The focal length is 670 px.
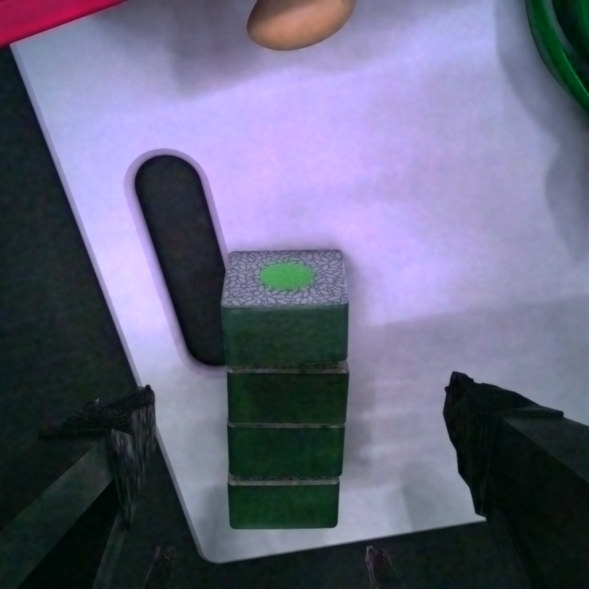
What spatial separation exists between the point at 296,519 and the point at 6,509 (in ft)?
0.501

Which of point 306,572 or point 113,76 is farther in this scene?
point 306,572

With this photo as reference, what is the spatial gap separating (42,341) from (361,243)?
0.121 metres

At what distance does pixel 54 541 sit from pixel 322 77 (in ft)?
0.476

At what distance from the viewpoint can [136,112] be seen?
199 mm

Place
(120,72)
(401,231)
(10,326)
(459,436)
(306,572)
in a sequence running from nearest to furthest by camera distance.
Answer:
(459,436) → (120,72) → (401,231) → (10,326) → (306,572)

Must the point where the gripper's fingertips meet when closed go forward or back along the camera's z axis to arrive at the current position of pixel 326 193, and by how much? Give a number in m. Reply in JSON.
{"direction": "forward", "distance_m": 0.063}

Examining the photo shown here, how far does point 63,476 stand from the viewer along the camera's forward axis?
0.102m

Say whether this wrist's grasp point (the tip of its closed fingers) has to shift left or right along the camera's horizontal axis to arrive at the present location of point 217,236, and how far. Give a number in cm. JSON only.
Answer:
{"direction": "left", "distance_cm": 2.6}

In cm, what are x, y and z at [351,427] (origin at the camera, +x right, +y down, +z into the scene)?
(2.2, 5.1, 25.8)

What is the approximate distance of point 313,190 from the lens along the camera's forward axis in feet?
0.695

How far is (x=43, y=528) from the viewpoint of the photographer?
0.096 meters

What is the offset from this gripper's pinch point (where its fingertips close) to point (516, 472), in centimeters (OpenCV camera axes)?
(3.7, 0.8, -3.5)

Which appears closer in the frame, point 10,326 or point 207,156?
point 207,156

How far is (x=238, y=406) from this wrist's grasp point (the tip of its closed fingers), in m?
0.061

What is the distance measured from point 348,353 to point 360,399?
0.021 m

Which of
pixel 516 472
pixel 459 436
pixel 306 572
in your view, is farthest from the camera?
pixel 306 572

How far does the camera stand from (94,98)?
0.196 metres

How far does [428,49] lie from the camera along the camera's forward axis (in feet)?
0.632

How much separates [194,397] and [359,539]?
10.1cm

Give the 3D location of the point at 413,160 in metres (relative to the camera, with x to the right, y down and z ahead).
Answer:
(0.037, -0.041, 0.208)

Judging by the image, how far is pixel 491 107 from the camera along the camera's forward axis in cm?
20.1

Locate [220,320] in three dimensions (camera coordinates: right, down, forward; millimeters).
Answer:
(-27, 9, 242)

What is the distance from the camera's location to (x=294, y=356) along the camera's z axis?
199 millimetres

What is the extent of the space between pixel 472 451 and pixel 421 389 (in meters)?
0.122

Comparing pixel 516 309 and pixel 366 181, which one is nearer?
pixel 366 181

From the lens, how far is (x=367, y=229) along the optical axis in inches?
8.61
